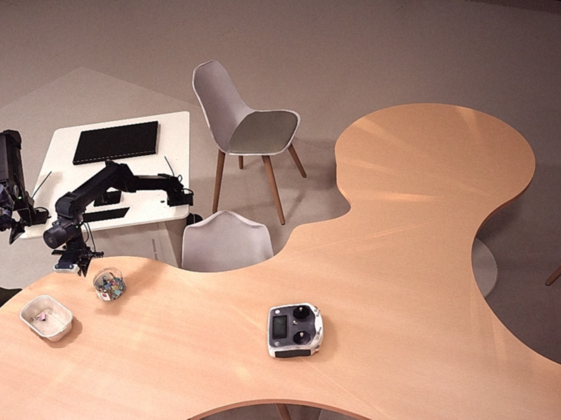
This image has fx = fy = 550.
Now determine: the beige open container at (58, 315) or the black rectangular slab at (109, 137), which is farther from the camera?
the black rectangular slab
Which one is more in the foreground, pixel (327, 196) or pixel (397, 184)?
pixel (397, 184)
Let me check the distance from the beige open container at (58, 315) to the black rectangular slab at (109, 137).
approx. 3.4 feet
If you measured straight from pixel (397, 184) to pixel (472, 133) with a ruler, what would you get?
approx. 1.6 feet
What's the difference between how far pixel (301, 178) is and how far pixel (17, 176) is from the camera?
approx. 4.8 feet
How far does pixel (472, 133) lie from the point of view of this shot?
approx. 7.9 feet
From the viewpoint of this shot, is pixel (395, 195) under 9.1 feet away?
yes
